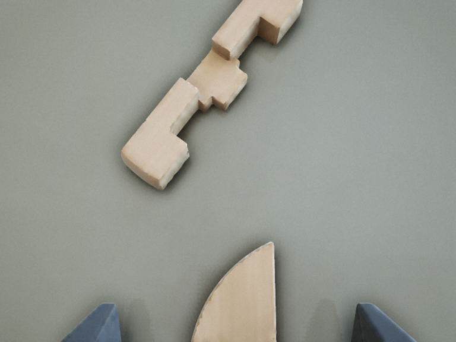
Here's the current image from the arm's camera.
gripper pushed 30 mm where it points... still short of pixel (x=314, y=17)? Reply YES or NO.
YES
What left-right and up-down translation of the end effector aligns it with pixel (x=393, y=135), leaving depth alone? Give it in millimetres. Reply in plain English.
Adjust 39 mm to the right and 23 mm up.
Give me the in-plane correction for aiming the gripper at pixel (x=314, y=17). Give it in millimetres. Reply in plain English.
Move 21 mm to the right and 47 mm up.
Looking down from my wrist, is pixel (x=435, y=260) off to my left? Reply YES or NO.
NO
